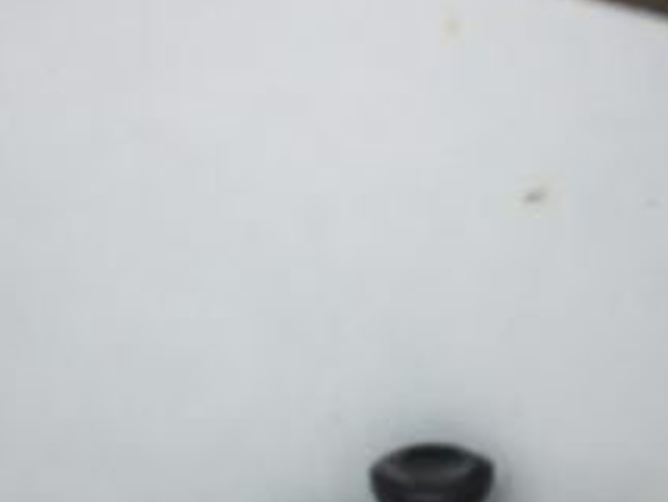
The spot at pixel (457, 459) is how far from the camera? Round it. -> The picture puts the spot at pixel (457, 459) at a depth of 0.18 m.
How far is the spot at pixel (438, 497) from me, looking through this camera? Round it. -> The z-distance from the camera to the spot at pixel (438, 497) is 0.17 m.
Quick one: depth of the spot at pixel (391, 497)? Round it. -> Relative to the camera, the spot at pixel (391, 497) sits at a depth of 0.18 m.
What's the camera's distance to the spot at pixel (435, 475)? Round it. -> The spot at pixel (435, 475) has a depth from the camera of 0.18 m.
At what distance from the camera does the spot at pixel (413, 459) appear? Round it. -> In this image, the depth of the spot at pixel (413, 459) is roughly 0.18 m.
